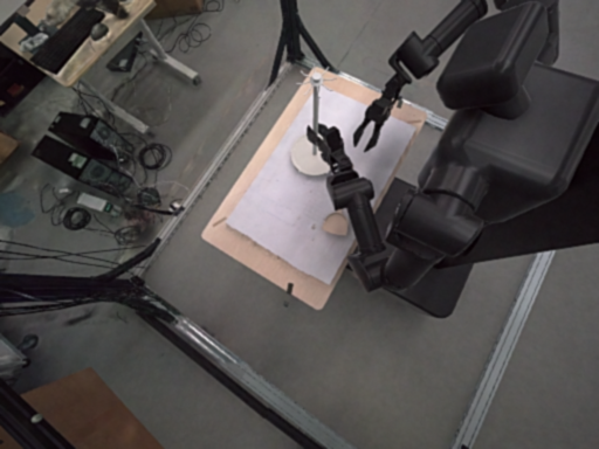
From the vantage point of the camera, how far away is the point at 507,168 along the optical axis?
439 mm

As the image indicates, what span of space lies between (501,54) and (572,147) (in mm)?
207

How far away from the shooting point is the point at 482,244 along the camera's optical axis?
0.816 meters

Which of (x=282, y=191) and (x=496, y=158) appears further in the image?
(x=282, y=191)

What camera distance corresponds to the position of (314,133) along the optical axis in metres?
0.934

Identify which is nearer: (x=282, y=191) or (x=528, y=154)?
(x=528, y=154)

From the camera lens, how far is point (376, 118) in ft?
3.109

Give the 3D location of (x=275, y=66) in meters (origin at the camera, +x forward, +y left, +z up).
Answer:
(1.918, 0.178, 1.178)

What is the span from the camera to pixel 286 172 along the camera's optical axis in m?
1.130

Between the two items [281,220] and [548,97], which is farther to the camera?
[281,220]

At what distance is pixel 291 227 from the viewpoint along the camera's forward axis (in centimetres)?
106.9

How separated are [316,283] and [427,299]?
2.033 ft

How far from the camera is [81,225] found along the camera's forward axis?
71.70 inches

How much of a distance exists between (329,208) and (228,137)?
1182 mm

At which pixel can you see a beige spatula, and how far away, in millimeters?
(337, 218), 1059 millimeters

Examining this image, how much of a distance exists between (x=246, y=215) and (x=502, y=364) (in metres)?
1.605

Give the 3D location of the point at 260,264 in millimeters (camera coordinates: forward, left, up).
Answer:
(1062, 161, -166)

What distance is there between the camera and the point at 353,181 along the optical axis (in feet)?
2.532
